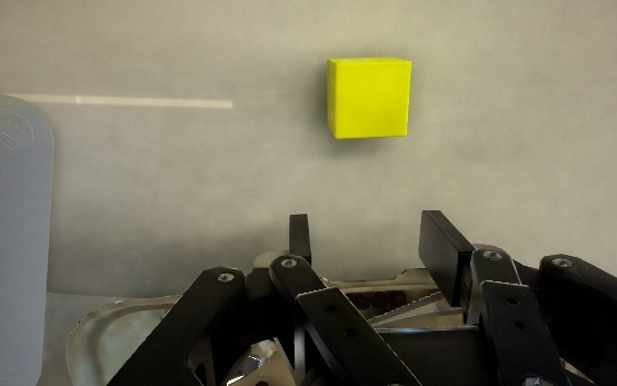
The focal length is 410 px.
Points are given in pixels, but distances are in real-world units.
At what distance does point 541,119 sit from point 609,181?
52mm

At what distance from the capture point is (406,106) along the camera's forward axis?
15.3 cm

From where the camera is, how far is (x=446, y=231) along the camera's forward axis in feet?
0.476

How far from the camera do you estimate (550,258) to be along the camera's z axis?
0.122m

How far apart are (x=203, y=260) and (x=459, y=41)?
0.154 metres

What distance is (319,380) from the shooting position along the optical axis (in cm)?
8.2

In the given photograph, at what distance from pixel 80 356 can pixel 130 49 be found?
0.127 metres

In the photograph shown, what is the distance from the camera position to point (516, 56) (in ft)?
0.577

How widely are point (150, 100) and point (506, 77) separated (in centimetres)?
15.5

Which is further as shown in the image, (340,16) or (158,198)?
(158,198)

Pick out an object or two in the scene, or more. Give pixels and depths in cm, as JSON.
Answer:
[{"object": "yellow cube", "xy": [356, 98], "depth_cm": 15.0}]

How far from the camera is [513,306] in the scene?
93mm

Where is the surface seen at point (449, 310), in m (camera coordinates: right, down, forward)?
(0.074, 0.062, 0.213)

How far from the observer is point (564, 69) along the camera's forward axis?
0.179 m

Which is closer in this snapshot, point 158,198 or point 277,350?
point 158,198

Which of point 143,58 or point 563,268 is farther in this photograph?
point 143,58

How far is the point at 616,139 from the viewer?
0.630 feet

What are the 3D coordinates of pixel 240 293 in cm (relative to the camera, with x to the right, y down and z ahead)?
(-1.9, 2.7, 11.1)
